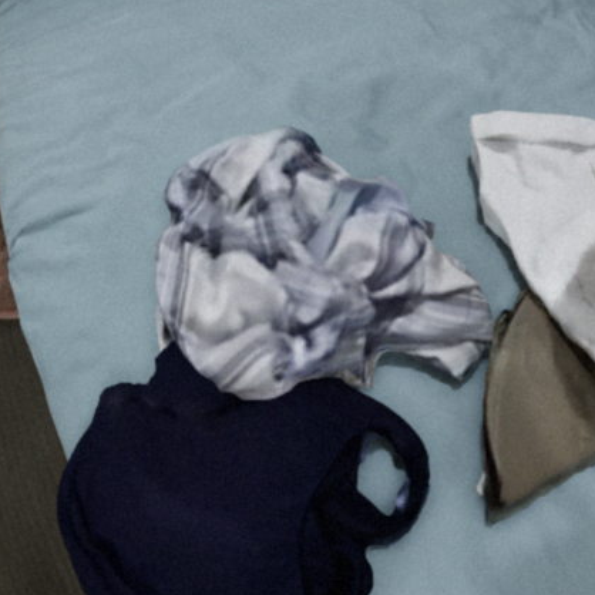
[request] How far does the dark navy cloth @ (251, 507) lie from the point of view of this shot? [centimetres]
[reply] 26.9 cm
[request] Less than 20 cm from the camera: is that where the spot at (547, 561) is?
[reply] no
[request] Range to the plaid shirt @ (296, 234)? [centimetres]
[reply] 34.0 cm
